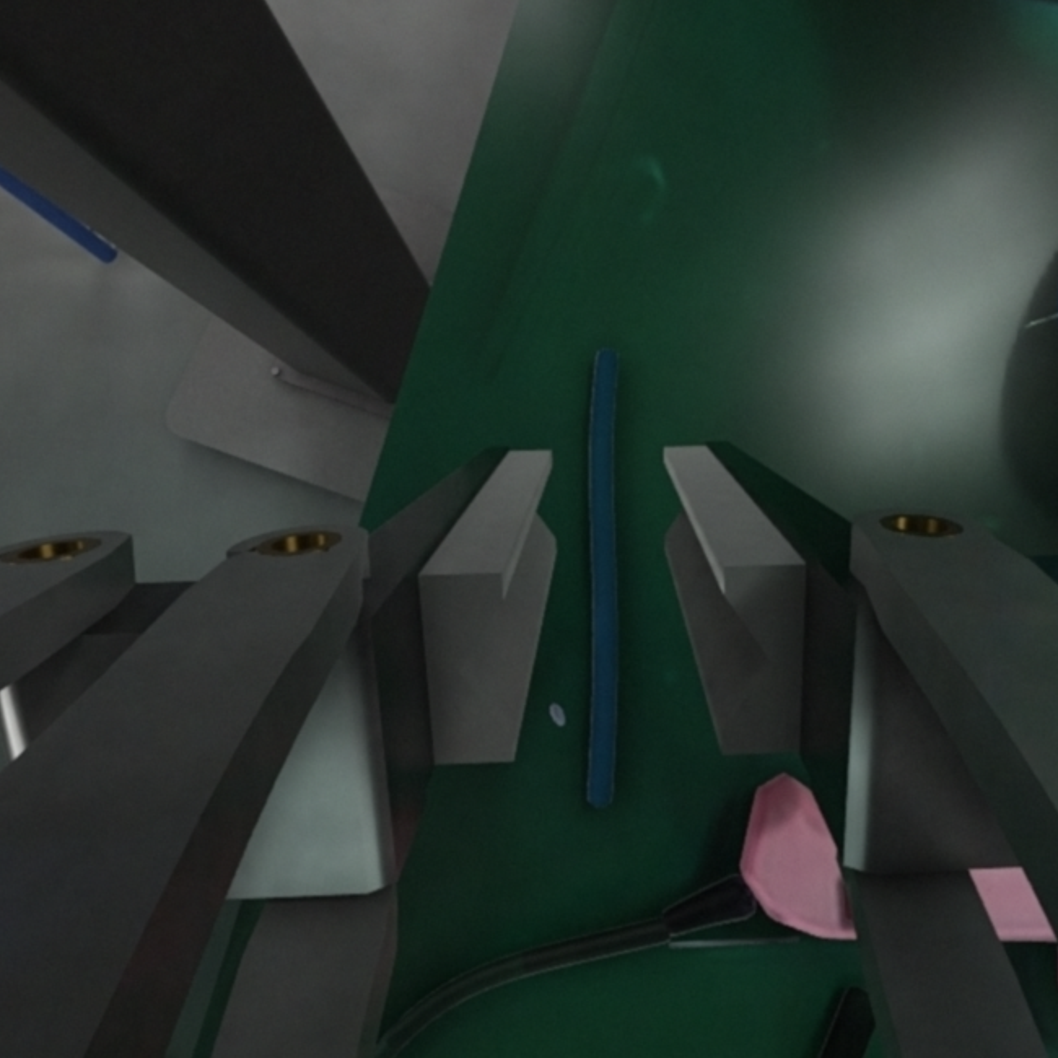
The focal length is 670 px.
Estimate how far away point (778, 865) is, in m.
0.144
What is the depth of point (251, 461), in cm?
87.9
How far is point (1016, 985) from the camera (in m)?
0.044
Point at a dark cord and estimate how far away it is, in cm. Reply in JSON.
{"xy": [482, 980], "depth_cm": 15.4}
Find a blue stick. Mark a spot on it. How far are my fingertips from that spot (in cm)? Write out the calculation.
Where the fingertips would meet: pixel (609, 502), depth ≈ 12.1 cm
Blue stick: pixel (603, 624), depth ≈ 17.0 cm
Forward = object depth − fingertip depth = 17.0 − 12.1 = 4.9 cm
Right of the fingertips ≈ -0.3 cm
Down from the fingertips ≈ 3.4 cm
Straight-line distance = √(forward² + right² + down²) = √(4.9² + (-0.3)² + 3.4²) = 6.0 cm
